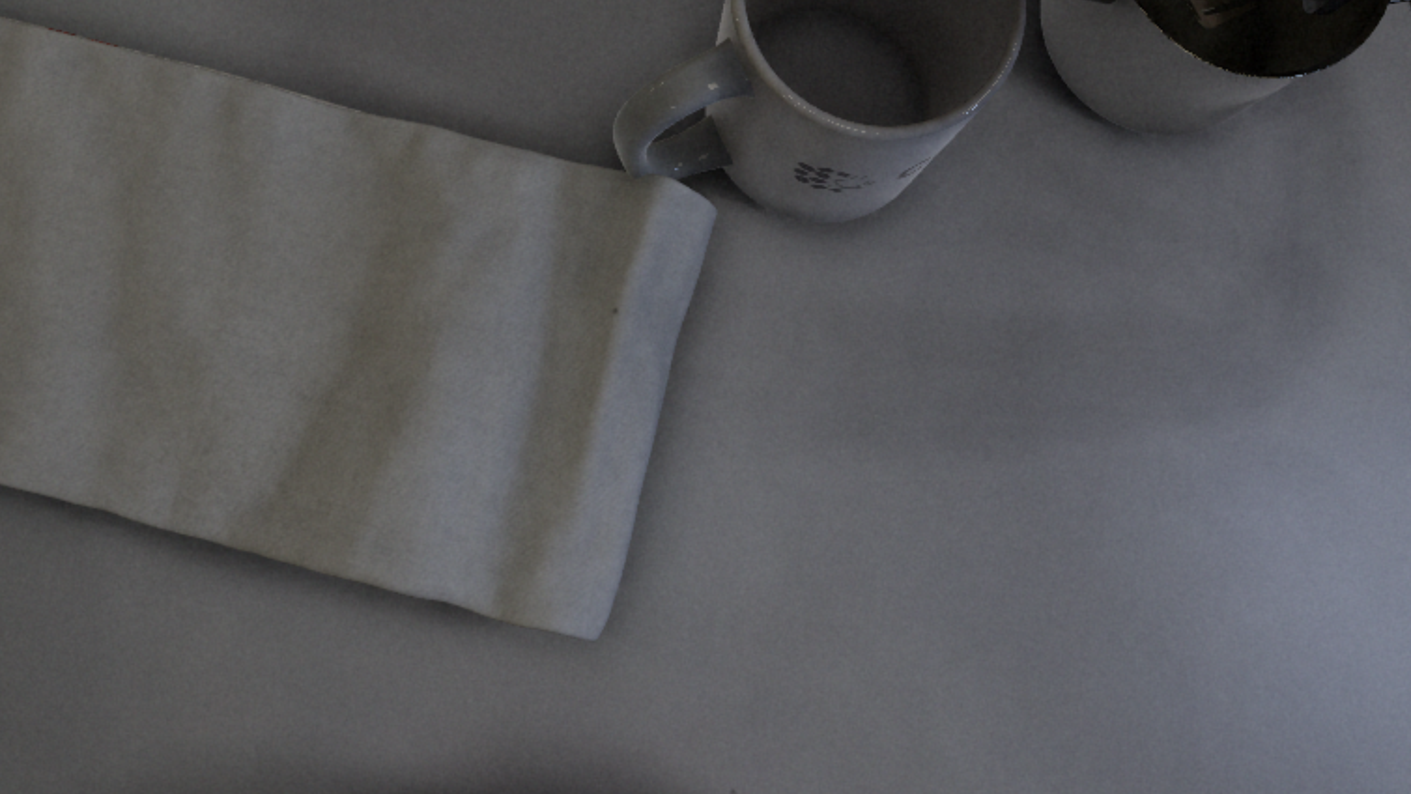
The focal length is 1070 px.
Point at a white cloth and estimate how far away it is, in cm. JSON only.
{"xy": [331, 365], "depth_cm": 33.0}
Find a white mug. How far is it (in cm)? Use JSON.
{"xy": [892, 45], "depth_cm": 38.3}
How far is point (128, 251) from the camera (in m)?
0.337
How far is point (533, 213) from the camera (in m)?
0.339
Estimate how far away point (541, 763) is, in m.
0.334
